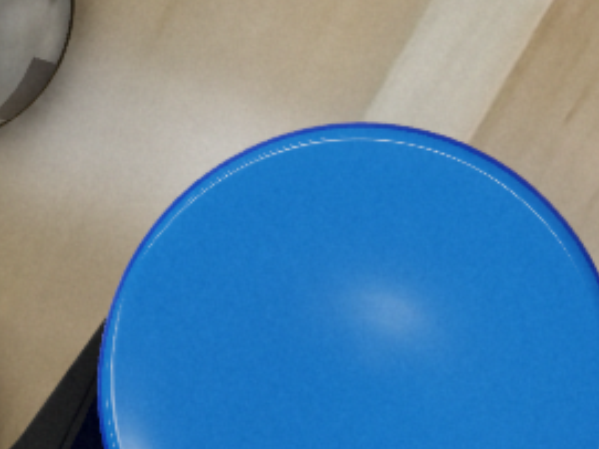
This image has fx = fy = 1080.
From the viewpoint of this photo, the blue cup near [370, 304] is 13 cm away.
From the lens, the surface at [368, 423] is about 13 cm away.
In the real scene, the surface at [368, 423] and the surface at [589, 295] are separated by 3 cm, point to point.
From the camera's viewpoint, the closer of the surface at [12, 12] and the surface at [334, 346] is the surface at [334, 346].
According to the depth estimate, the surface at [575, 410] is 12 cm from the camera.
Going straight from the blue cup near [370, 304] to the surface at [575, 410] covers 3 cm.
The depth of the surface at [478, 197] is 13 cm.
